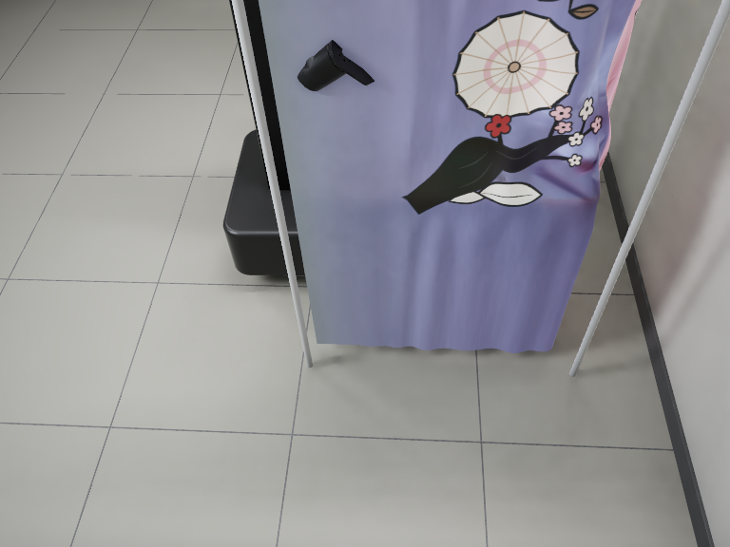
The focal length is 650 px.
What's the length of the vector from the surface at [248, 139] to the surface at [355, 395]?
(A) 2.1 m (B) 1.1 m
B
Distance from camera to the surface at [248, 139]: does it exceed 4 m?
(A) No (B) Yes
A
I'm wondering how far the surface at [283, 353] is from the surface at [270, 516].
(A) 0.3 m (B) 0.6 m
B
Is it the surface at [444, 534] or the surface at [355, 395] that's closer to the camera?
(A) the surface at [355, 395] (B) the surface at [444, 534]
B
